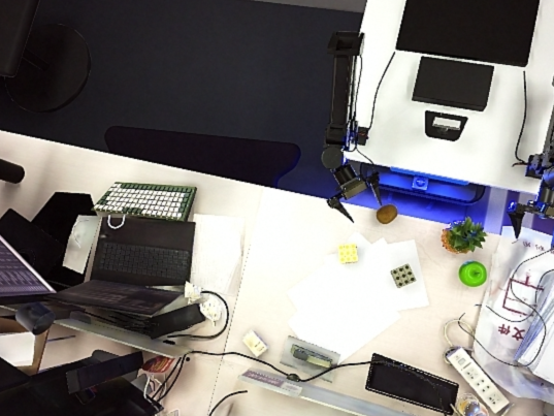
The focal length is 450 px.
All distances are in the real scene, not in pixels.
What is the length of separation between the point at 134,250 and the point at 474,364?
45.31 inches

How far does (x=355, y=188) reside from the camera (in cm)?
120.0

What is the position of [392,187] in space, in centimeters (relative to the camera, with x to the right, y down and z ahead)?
(53.8, -9.6, 207.9)

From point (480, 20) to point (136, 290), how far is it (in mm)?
1442

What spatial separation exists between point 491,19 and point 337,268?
961 mm

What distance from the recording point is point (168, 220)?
5.176 ft

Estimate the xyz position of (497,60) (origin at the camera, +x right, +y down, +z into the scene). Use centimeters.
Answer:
(71.3, -47.6, 144.0)

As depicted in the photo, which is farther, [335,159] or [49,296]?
[49,296]

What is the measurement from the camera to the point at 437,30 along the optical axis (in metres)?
1.50

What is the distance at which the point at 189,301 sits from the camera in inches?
58.12

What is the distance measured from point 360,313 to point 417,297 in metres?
0.18

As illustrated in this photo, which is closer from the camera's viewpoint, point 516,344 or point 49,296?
point 516,344

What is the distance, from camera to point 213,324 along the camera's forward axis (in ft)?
4.83

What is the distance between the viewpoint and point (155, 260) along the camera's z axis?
1.56 m

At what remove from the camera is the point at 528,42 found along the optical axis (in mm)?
1428

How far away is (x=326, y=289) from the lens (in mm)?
1442

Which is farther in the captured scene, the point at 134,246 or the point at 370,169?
the point at 370,169
